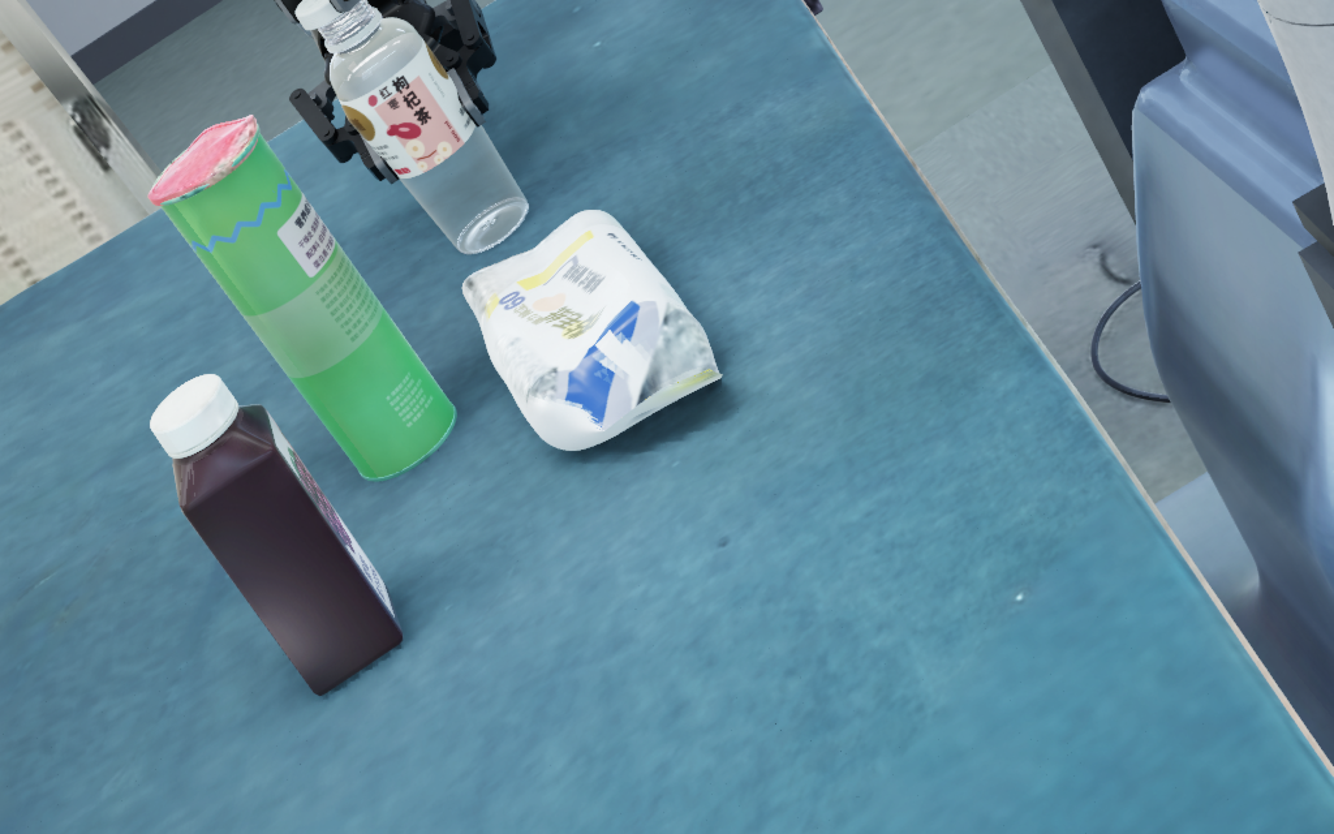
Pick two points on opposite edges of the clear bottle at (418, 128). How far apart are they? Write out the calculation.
True span ≈ 5.9 cm
Edges: (380, 155), (458, 101)
Apparent span = √((458 - 380)² + (155 - 101)²) = 95 px
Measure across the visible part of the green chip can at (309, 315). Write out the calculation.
True span ≈ 6.5 cm
Edges: (265, 347), (362, 277)
Apparent span = √((362 - 265)² + (347 - 277)²) = 120 px
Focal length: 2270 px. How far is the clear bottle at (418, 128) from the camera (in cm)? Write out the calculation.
Depth = focal length · true span / apparent span = 2270 · 5.9 / 95 = 141.0 cm
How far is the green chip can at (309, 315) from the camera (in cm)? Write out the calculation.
Depth = focal length · true span / apparent span = 2270 · 6.5 / 120 = 123.0 cm
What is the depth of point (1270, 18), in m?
0.865
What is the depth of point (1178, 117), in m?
1.230
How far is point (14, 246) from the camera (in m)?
1.901
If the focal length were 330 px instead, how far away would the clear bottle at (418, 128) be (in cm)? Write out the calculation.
Depth = focal length · true span / apparent span = 330 · 5.9 / 95 = 20.5 cm
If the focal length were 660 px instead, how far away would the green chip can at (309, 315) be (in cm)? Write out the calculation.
Depth = focal length · true span / apparent span = 660 · 6.5 / 120 = 35.8 cm
